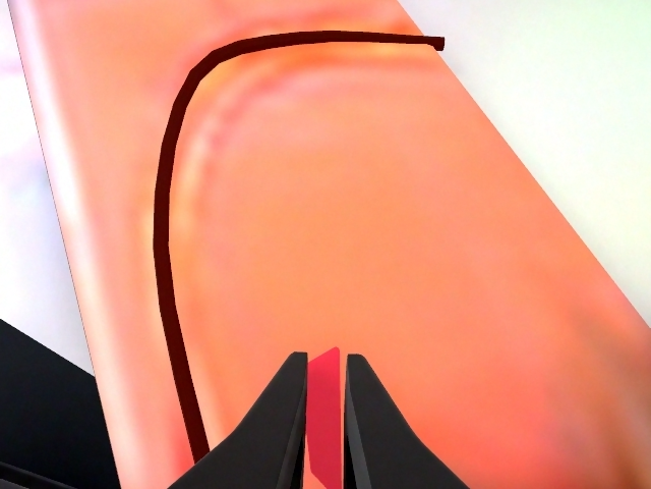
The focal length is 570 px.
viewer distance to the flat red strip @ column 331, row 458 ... 108 mm
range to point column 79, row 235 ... 147 mm
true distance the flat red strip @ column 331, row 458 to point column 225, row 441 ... 42 mm
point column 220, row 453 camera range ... 69 mm
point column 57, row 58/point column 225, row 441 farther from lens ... point column 57, row 58
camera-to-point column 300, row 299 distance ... 141 mm
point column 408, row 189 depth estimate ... 152 mm
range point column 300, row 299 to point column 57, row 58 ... 103 mm
